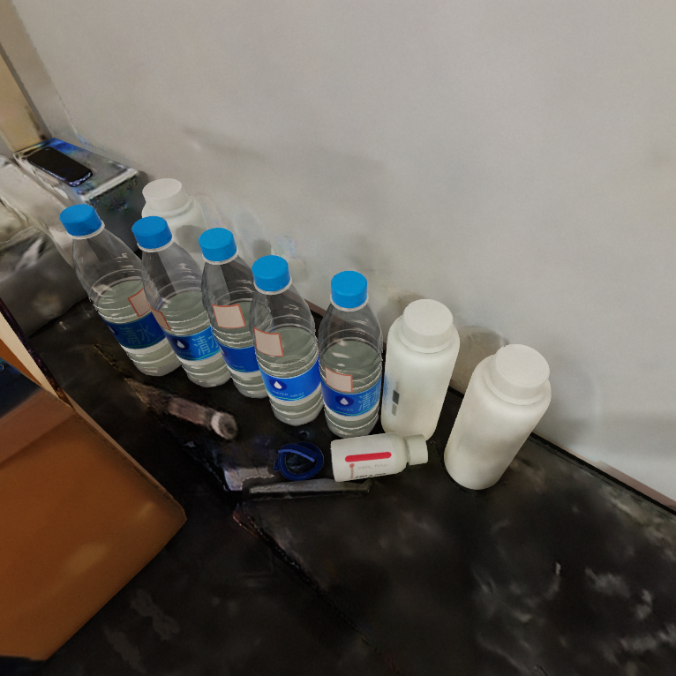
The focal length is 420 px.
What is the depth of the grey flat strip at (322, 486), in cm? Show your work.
Actual size ≈ 13.0 cm
Edges: (248, 492), (371, 483)
Size in the image = √((371 - 248)² + (492 - 483)²) = 123 px
Depth = focal length · actual size / size in the image = 420 · 13.0 / 123 = 44.4 cm
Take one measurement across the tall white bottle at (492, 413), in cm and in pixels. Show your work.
Actual size ≈ 6.3 cm
Edges: (464, 395), (527, 437)
Size in the image = √((527 - 464)² + (437 - 395)²) = 76 px
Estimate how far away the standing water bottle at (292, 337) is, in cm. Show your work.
Actual size ≈ 5.9 cm
Edges: (254, 347), (314, 333)
Size in the image = √((314 - 254)² + (347 - 333)²) = 62 px
Depth = focal length · actual size / size in the image = 420 · 5.9 / 62 = 40.0 cm
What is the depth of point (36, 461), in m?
0.245
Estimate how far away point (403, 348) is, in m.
0.371
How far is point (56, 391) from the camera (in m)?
0.235
